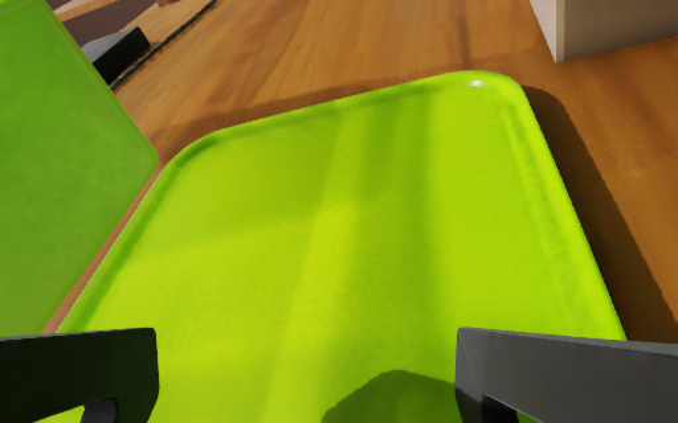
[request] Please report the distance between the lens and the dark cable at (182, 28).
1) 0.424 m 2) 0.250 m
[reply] 1) 0.424 m
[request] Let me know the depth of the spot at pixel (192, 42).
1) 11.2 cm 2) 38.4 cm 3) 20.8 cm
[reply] 2) 38.4 cm
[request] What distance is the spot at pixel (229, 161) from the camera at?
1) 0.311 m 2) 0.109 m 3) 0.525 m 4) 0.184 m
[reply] 4) 0.184 m
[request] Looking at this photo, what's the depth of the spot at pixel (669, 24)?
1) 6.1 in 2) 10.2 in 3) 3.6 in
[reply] 1) 6.1 in
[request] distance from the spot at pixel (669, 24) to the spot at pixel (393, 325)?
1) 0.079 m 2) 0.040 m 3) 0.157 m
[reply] 3) 0.157 m
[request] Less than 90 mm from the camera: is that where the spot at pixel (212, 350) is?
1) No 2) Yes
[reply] 1) No
